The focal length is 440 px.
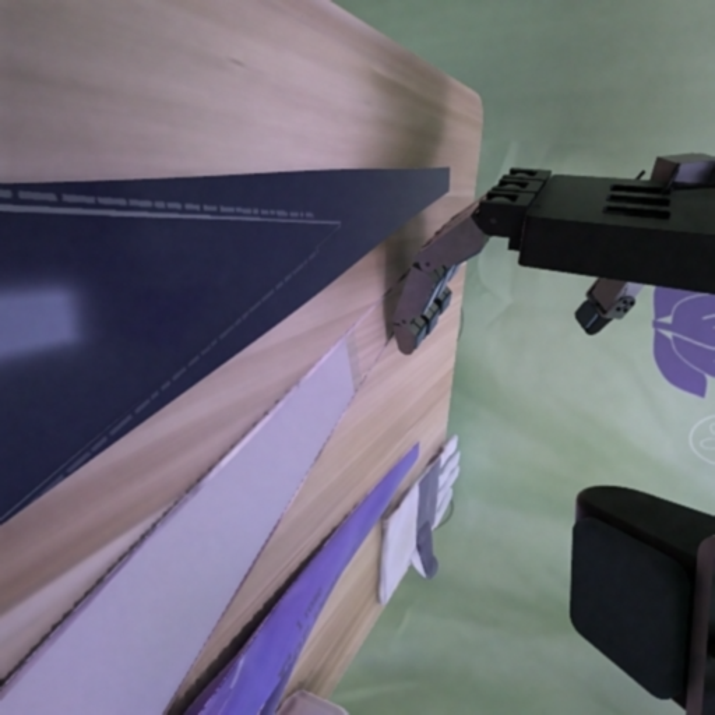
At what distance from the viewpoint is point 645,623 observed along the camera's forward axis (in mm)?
66

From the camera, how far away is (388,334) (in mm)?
409

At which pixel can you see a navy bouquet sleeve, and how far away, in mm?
(204, 281), 208 mm

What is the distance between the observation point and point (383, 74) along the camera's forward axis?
1.016 feet

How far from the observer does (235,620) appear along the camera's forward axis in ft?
0.955

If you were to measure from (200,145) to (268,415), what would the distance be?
15.0cm

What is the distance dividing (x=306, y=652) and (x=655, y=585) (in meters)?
0.415

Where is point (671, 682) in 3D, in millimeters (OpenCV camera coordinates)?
(45, 47, 64)

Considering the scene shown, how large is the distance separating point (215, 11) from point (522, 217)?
0.658ft

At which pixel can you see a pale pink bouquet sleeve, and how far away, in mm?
(147, 645), 224 mm

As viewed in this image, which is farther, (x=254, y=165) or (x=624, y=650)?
(x=254, y=165)

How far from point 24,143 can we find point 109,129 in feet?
0.098

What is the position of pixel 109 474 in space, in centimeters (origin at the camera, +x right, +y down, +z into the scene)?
(-10.6, 5.0, 18.9)

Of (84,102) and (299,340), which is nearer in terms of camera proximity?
(84,102)

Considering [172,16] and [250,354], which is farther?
[250,354]

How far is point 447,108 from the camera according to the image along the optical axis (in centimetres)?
41.8

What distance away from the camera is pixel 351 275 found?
12.93 inches

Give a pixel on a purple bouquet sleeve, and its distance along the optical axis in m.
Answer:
(307,594), 0.340 m

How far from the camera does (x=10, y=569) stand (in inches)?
6.37

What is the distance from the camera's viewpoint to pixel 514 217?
28.7 cm
